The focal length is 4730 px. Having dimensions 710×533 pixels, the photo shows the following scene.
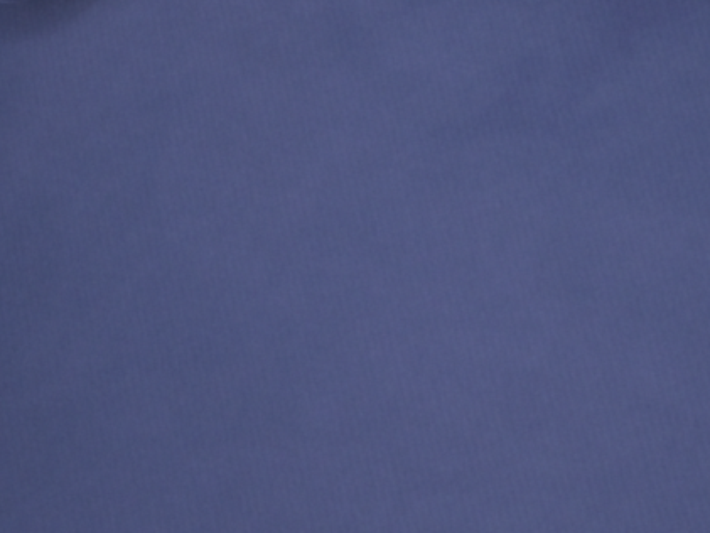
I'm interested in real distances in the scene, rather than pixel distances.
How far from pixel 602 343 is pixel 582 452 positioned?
0.088 feet

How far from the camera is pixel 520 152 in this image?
104.4 centimetres

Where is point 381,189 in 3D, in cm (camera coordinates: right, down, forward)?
(0.6, -1.7, 104.9)

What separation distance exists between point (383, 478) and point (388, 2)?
129 millimetres

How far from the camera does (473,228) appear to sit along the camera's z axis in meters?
1.03

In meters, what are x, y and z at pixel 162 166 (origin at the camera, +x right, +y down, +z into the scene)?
(-0.043, -0.023, 1.071)

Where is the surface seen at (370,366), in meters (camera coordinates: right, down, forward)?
(0.003, 0.022, 1.022)

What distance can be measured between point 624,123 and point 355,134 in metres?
0.06

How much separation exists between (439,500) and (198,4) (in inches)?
6.14

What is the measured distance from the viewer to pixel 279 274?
3.424 ft

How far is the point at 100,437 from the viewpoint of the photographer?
1032mm

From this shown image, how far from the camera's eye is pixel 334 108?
3.499 feet

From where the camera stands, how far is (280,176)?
1059mm

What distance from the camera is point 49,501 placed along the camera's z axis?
40.41 inches

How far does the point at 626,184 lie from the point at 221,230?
9.3 cm

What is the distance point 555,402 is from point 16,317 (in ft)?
0.43

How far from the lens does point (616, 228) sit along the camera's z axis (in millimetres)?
1024

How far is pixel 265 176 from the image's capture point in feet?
3.48
